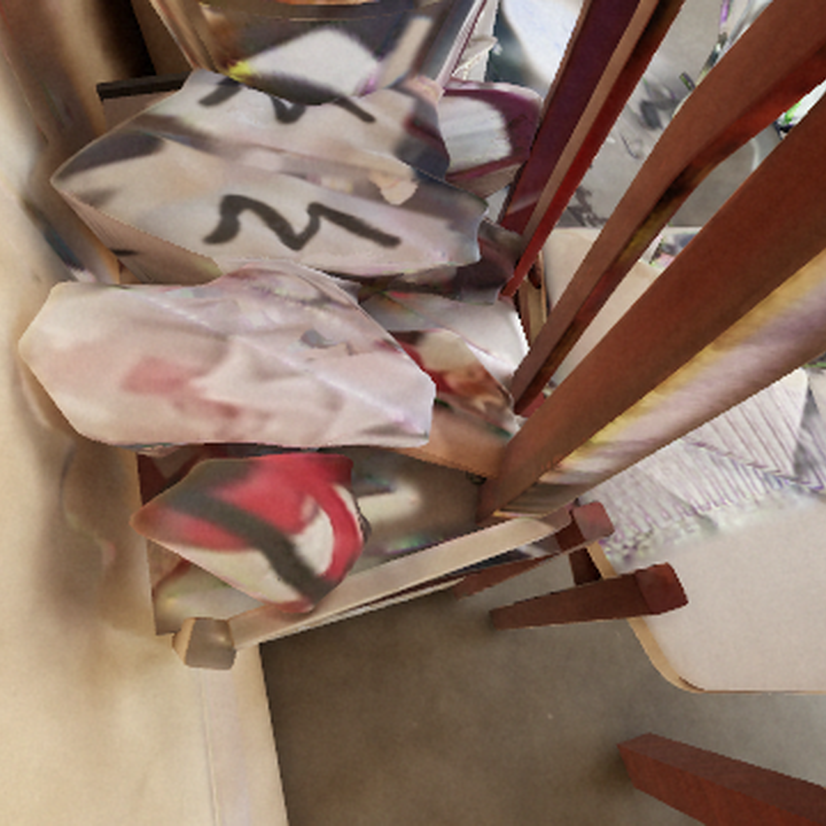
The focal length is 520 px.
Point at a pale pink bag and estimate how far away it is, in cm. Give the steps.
Location: (253, 395)
Opposite edges: (34, 374), (403, 349)
Size in pixels = sqrt((403 - 34)**2 + (374 - 349)**2) = 370 px
Physical size ~ 22.5 cm
Distance from the camera = focal length * physical size / size in pixels = 520 * 22.5 / 370 = 31.6 cm
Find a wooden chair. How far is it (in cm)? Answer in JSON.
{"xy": [767, 581], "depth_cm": 44.9}
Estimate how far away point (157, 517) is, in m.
0.273
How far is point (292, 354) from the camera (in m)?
0.309
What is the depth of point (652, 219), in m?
0.250
